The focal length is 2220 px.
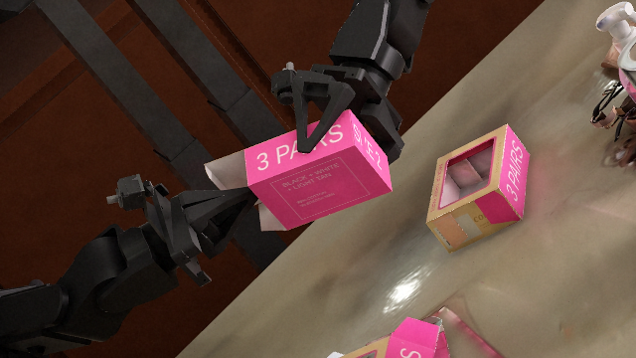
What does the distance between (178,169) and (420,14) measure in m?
0.551

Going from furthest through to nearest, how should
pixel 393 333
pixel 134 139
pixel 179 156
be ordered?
pixel 134 139 > pixel 179 156 > pixel 393 333

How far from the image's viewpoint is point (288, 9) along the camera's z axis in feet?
11.760

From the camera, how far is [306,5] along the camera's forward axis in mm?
3593

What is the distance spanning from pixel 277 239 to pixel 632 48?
0.930 m

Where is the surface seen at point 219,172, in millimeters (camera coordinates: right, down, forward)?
(-102, -7, 2290)

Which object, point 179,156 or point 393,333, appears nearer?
point 393,333

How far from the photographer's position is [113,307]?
2285 millimetres

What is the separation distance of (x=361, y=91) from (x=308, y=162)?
0.364 feet

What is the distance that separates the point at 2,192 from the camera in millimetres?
3507

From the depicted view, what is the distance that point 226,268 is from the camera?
3.663 meters

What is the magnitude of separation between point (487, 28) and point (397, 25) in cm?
142.8

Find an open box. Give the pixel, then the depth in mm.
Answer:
(488, 176), 2329 mm

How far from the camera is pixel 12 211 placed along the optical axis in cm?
352.0

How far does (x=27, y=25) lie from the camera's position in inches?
144.28

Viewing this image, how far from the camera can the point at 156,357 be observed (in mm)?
3663

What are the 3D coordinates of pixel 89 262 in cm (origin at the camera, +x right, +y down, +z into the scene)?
(-23.6, 8.6, 228.9)

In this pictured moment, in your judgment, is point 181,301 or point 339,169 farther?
point 181,301
